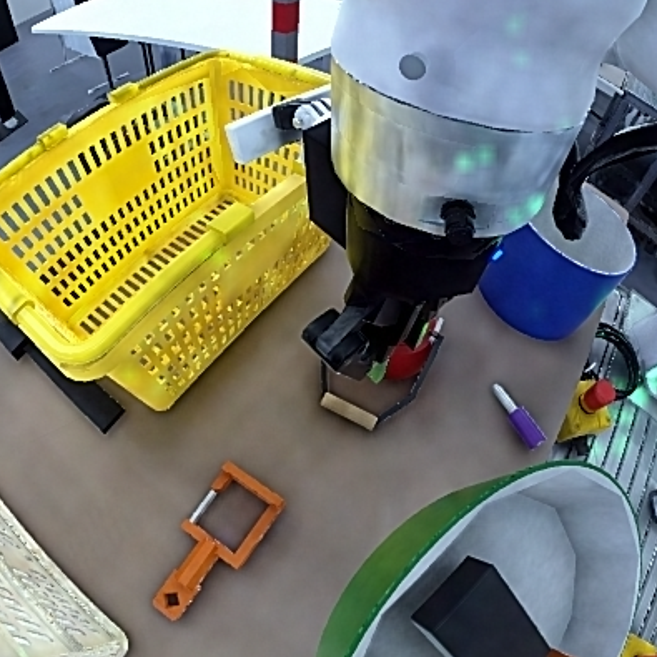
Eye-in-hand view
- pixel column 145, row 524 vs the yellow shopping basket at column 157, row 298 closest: The yellow shopping basket at column 157, row 298
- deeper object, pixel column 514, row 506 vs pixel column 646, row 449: Pixel column 646, row 449
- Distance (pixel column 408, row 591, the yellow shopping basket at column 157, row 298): 210 millimeters
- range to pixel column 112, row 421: 381 millimeters
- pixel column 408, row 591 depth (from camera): 81 millimeters
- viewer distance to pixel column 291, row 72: 403 millimeters
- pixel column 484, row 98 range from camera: 98 millimeters
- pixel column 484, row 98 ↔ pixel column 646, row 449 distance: 681 millimeters
